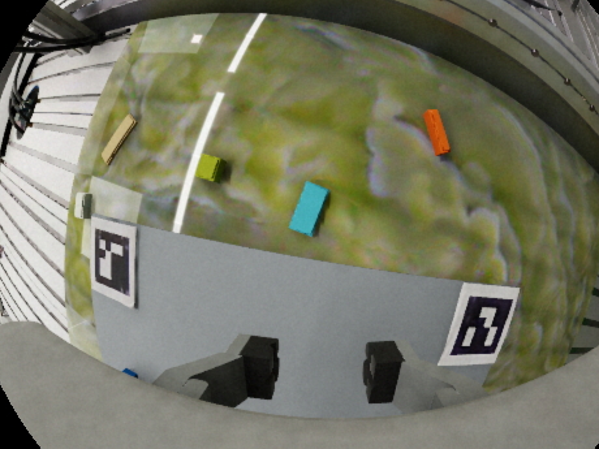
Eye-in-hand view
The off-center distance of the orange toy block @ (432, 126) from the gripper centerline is 7.5 cm to the right.
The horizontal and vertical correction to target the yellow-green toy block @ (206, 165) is 7.5 cm to the left and 8.6 cm up.
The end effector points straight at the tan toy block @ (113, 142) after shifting 18.1 cm to the left and 12.0 cm up.
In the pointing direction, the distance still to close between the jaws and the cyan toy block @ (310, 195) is 6.9 cm.
